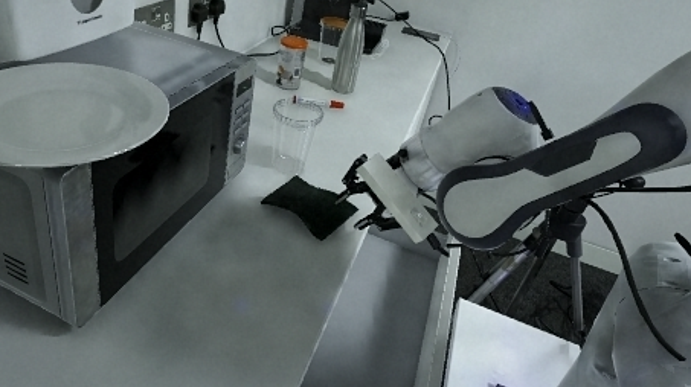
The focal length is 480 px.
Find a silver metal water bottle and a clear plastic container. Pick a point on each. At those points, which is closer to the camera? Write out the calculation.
Silver metal water bottle: at (354, 43), depth ≈ 129.0 cm
Clear plastic container: at (305, 116), depth ≈ 99.9 cm
Depths: 99.9 < 129.0
Answer: clear plastic container
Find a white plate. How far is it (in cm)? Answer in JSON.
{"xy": [66, 125], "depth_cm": 54.0}
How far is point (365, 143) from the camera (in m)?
1.139
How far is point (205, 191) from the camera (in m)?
0.815
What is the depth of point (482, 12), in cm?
200.2
